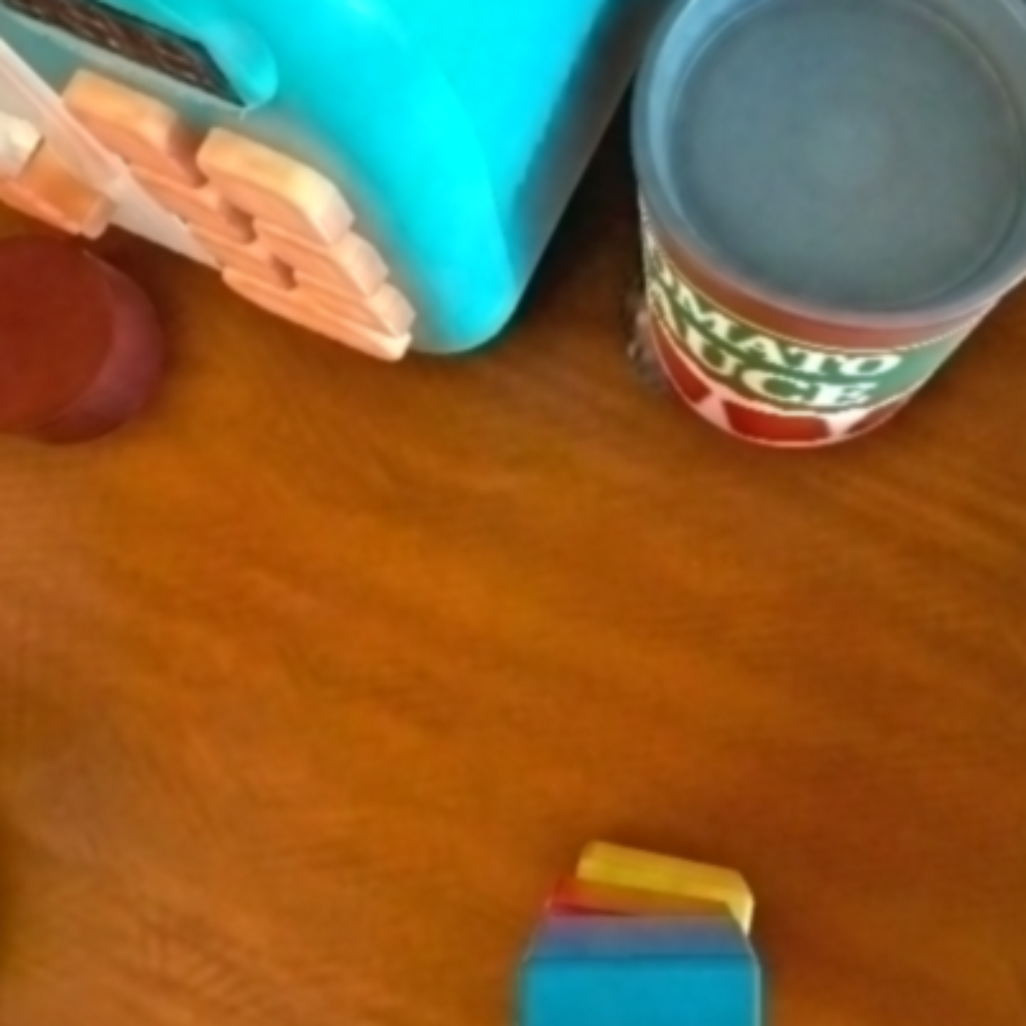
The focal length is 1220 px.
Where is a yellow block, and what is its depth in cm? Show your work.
Pixel: (629, 869)
Endpoints: (584, 848), (752, 907)
Apparent size = √((752 - 584)² + (907 - 848)²) = 178 px
Real size ≈ 3.3 cm
Distance = focal length · real size / apparent size = 1220 · 3.3 / 178 = 22.6 cm
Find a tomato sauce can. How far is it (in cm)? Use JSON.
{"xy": [789, 162], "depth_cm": 19.5}
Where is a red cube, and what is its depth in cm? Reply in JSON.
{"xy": [631, 899], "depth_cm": 19.7}
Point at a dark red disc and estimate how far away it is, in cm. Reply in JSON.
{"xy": [37, 335], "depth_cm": 24.1}
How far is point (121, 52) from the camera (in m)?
0.139
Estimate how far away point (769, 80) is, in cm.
19.8
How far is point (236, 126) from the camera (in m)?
0.155
